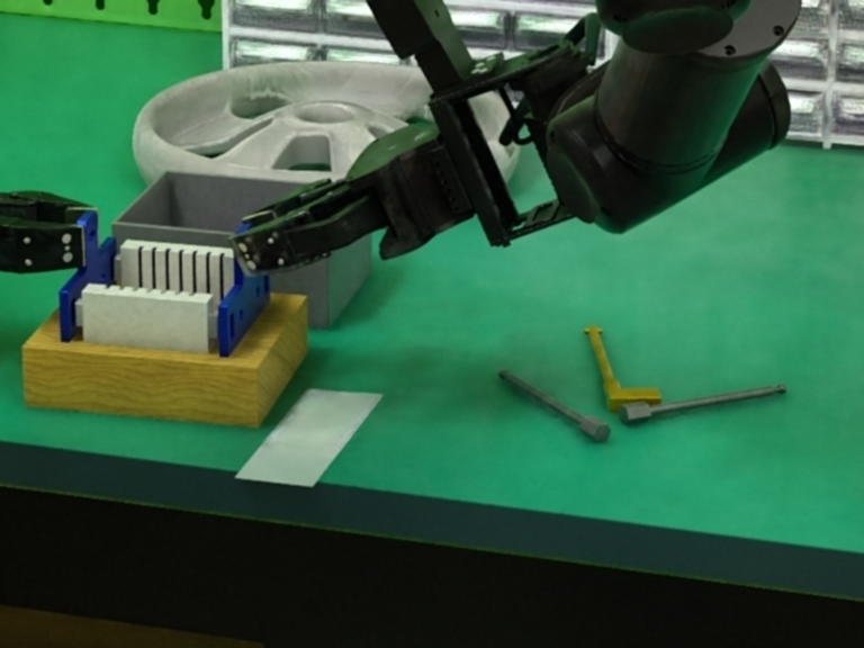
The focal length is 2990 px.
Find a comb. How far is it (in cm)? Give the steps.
Pixel: (191, 320)
Endpoints: (144, 347), (149, 292)
Size in the image = √((149 - 144)² + (347 - 292)²) = 55 px
Real size ≈ 3.5 cm
Depth = focal length × real size / size in the image = 2990 × 3.5 / 55 = 190.3 cm
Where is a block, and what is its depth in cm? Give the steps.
Pixel: (142, 390)
Endpoints: (22, 360), (302, 360)
Size in the image = 302 - 22 = 280 px
Real size ≈ 18.1 cm
Depth = focal length × real size / size in the image = 2990 × 18.1 / 280 = 193.3 cm
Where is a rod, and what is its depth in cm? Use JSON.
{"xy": [628, 413], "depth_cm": 183.3}
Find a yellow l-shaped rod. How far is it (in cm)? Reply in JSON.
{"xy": [609, 385], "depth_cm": 187.4}
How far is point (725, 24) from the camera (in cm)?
144.3
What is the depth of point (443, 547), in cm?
283.0
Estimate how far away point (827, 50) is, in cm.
231.5
